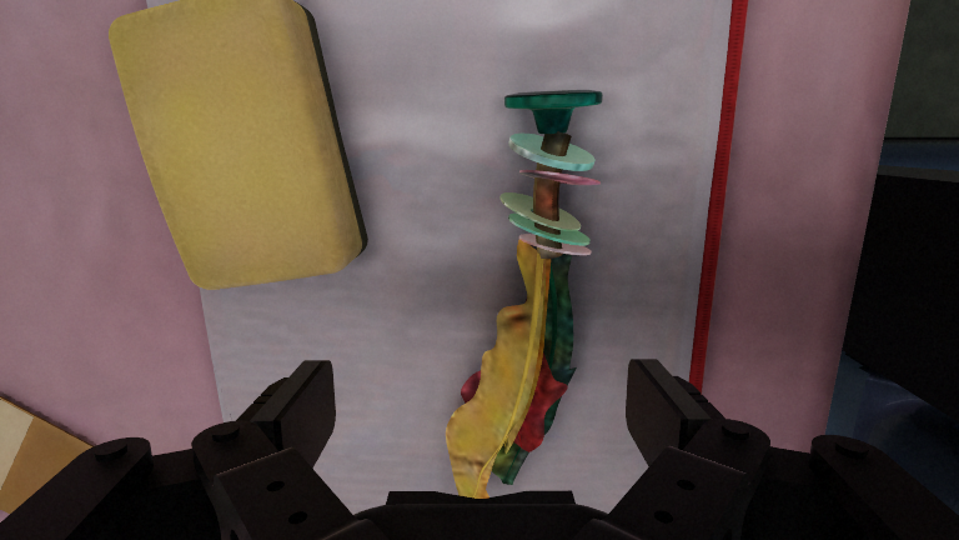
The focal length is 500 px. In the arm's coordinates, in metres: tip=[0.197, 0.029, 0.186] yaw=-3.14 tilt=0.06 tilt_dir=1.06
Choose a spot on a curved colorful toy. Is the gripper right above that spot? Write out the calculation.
Curved colorful toy: pixel (520, 369)
Where the gripper would land: (486, 291)
Error right in the picture ≈ 0.015 m
Error up in the picture ≈ -0.026 m
Picture right, in the arm's axes = (cos(yaw), sin(yaw)) = (cos(-3.14), sin(-3.14)) = (-1.000, -0.002)
Picture up, in the arm's axes = (-sin(yaw), cos(yaw)) = (0.002, -1.000)
Move = error right × picture right + error up × picture up = 0.015 × (-1.000, -0.002) + (-0.026) × (0.002, -1.000) = (-0.015, 0.026) m
Goal = tip + move = (0.197, 0.029) + (-0.015, 0.026) = (0.182, 0.055) m
Length of the move = √((-0.015)² + 0.026²) = 0.030 m
Lined up (within 0.02 m)? 0.030 ≥ 0.02, so no
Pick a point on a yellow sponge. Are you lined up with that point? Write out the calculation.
Yellow sponge: pixel (259, 169)
Where the gripper would land: (486, 291)
Error right in the picture ≈ -0.088 m
Error up in the picture ≈ 0.060 m
Picture right, in the arm's axes = (cos(yaw), sin(yaw)) = (cos(-3.14), sin(-3.14)) = (-1.000, -0.002)
Picture up, in the arm's axes = (-sin(yaw), cos(yaw)) = (0.002, -1.000)
Move = error right × picture right + error up × picture up = -0.088 × (-1.000, -0.002) + 0.060 × (0.002, -1.000) = (0.088, -0.060) m
Goal = tip + move = (0.197, 0.029) + (0.088, -0.060) = (0.285, -0.031) m
Length of the move = √(0.088² + (-0.060)²) = 0.107 m
Lined up (within 0.02 m)? 0.107 ≥ 0.02, so no
